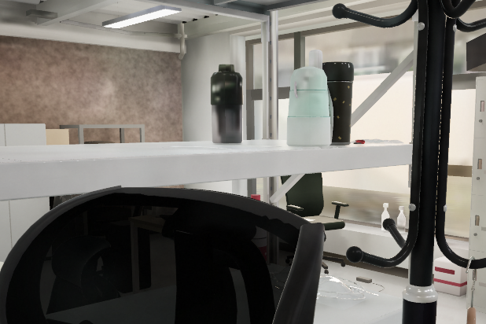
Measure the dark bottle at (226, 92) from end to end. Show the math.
Real size ≈ 20.3 cm
Opposite edges: (226, 64), (226, 142)
Apparent size = 142 - 64 = 78 px
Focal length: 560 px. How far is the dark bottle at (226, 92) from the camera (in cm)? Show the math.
Distance from the camera = focal length * real size / apparent size = 560 * 20.3 / 78 = 145.7 cm
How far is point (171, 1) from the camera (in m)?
1.556
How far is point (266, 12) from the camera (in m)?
1.793
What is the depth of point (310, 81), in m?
1.224
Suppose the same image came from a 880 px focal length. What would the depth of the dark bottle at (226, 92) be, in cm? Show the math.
Distance from the camera = focal length * real size / apparent size = 880 * 20.3 / 78 = 229.0 cm
